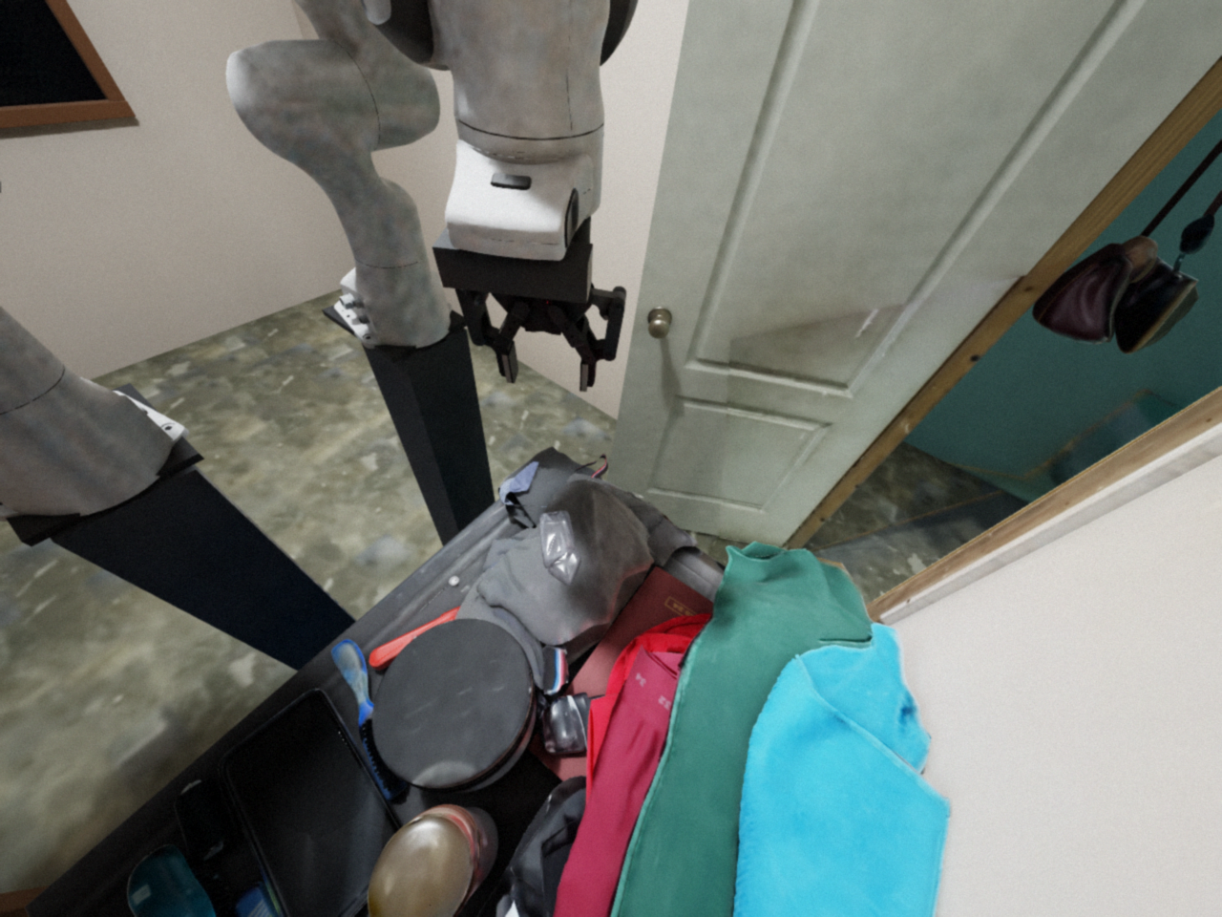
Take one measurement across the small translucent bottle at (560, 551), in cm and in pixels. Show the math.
Real size ~ 8.4 cm
Edges: (553, 511), (566, 585)
Size in pixels = sqrt((566 - 553)**2 + (585 - 511)**2) = 75 px
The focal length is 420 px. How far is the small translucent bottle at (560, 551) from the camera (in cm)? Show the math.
Distance = focal length * real size / size in pixels = 420 * 8.4 / 75 = 47.0 cm
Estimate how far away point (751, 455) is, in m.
1.430
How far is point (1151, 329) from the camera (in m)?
0.913
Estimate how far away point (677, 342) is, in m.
1.134
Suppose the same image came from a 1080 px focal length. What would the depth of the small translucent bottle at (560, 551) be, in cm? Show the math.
Distance = focal length * real size / size in pixels = 1080 * 8.4 / 75 = 121.0 cm
